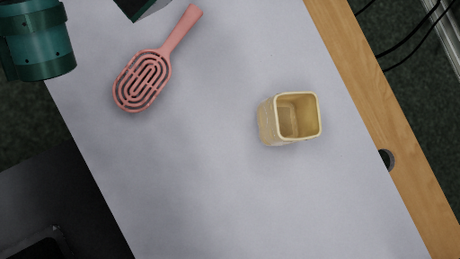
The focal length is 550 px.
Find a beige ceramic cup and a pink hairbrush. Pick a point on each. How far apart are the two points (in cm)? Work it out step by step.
Beige ceramic cup: pixel (287, 121), depth ≈ 103.2 cm
Pink hairbrush: pixel (178, 32), depth ≈ 97.4 cm
Gap across the image ≈ 25.3 cm
Depth gap = 103.2 - 97.4 = 5.8 cm
Distance = √(gap across the image² + depth gap²) = √(25.3² + 5.8²) = 26.0 cm
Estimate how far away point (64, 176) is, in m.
1.172
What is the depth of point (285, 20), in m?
1.058
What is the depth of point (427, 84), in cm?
184.1
